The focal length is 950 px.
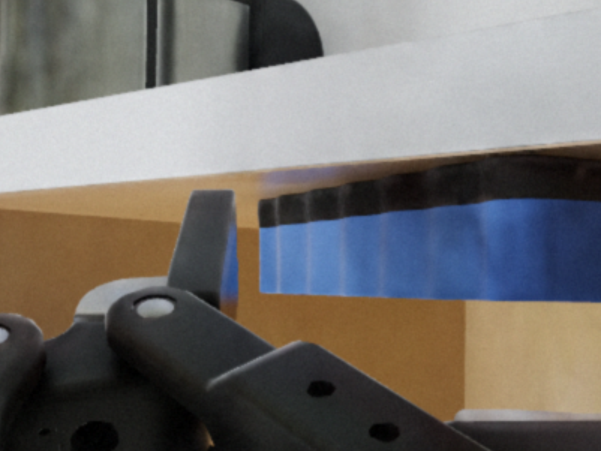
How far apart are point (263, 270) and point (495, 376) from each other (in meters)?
0.255

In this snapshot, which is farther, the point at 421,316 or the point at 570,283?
the point at 421,316

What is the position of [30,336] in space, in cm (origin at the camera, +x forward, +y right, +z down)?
(11.0, -3.1, 1.3)

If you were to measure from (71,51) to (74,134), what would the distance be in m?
0.259

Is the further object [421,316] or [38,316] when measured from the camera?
[421,316]

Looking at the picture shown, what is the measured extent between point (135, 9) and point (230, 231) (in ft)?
1.177

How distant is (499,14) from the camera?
49.2 cm

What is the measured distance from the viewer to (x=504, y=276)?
138mm

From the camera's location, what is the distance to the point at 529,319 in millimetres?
438

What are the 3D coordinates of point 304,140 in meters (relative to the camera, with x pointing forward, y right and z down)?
(0.164, 0.001, -0.015)

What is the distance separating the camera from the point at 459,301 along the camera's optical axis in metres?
0.458

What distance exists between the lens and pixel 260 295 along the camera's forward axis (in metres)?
0.357

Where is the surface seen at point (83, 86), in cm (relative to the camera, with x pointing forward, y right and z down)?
(45.7, -10.3, -6.6)

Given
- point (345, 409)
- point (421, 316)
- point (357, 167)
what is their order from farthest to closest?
point (421, 316) → point (357, 167) → point (345, 409)

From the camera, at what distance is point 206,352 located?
0.105 m

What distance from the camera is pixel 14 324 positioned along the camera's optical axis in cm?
11.2

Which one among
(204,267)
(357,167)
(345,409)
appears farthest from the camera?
(357,167)

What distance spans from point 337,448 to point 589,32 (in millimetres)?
75

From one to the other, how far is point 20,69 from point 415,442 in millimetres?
401

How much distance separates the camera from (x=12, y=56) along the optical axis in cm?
45.0

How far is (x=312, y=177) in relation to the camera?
0.586 ft

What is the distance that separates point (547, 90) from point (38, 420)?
0.081 metres

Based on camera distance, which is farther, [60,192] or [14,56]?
[14,56]
